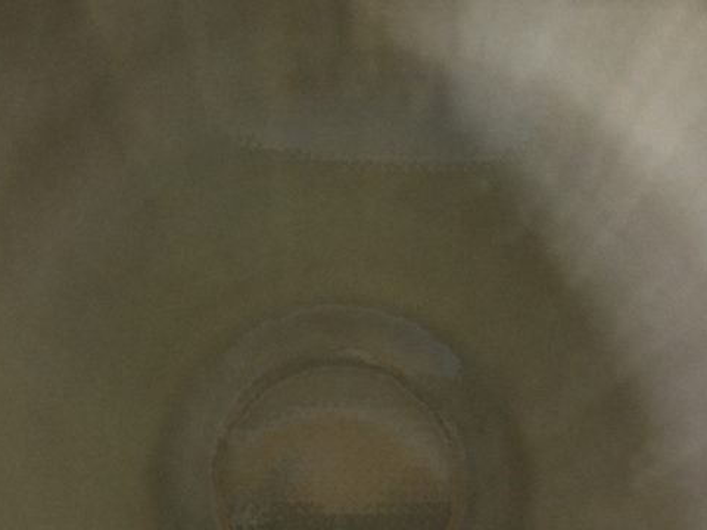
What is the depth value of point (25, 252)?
Looks like 7.1 centimeters.
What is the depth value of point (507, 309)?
Looks like 11.5 centimeters.
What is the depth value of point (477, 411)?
Looks like 13.0 centimeters.
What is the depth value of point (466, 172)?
Looks like 10.0 centimeters.
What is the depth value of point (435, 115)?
Looks like 9.3 centimeters.
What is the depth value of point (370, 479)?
Looks like 12.7 centimeters.
